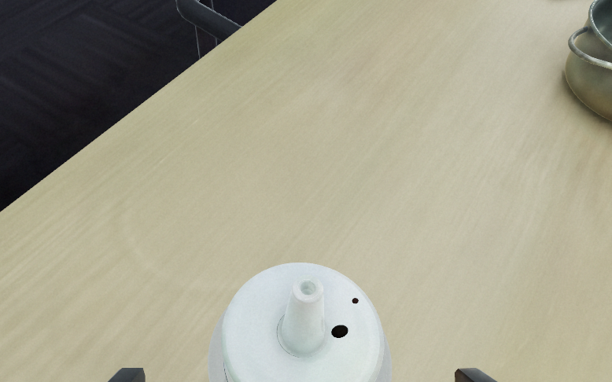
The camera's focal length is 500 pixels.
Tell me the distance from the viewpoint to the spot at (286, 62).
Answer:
I'd estimate 17.0 inches.
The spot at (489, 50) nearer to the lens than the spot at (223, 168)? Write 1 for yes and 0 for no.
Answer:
0
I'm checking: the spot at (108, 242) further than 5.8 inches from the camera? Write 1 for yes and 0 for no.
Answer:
1
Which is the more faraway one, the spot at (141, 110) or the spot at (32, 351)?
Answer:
the spot at (141, 110)
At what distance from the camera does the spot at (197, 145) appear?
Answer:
About 14.4 inches from the camera.
